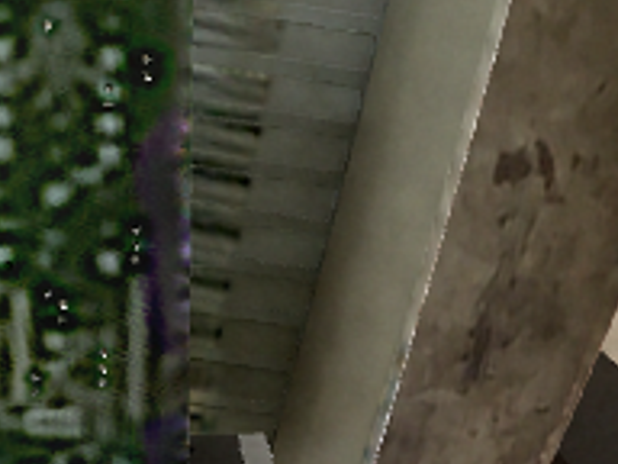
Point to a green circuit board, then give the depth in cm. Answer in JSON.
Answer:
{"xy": [53, 291], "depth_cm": 16.5}

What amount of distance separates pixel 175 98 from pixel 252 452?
6.1 centimetres

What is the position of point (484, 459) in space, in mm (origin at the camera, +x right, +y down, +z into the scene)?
(99, 131, 614)

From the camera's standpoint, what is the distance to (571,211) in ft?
1.882

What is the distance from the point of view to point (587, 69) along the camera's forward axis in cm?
55.0

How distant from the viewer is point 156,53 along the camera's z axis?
163 mm

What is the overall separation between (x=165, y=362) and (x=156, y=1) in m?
0.059

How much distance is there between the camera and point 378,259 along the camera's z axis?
0.710 feet

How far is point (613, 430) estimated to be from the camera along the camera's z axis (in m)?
0.868

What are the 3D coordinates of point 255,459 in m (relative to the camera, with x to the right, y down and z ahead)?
(-0.009, 0.039, 0.174)

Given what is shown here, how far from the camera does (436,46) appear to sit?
206 millimetres

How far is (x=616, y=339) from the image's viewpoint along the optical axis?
5.014 feet

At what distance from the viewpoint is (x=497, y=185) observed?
561 mm
